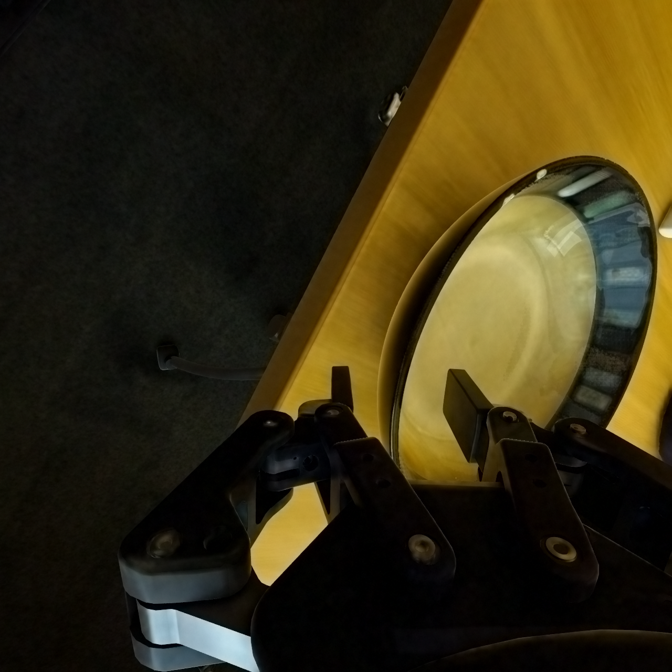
* **sensor-to-spot at pixel <492, 506> distance:** 90 millimetres
* **depth gap the spot at pixel <175, 199> vs the spot at pixel <567, 557>:** 736 millimetres
* **Euclidean the spot at pixel <61, 353>–the spot at pixel <653, 326>:** 950 millimetres
* **camera depth of the spot at pixel <61, 353>:** 783 millimetres
* **the spot at pixel <39, 143> camera distance:** 676 millimetres
* **estimated depth of the spot at pixel <653, 326>:** 405 millimetres
* **camera depth of the spot at pixel <638, 212>:** 207 millimetres
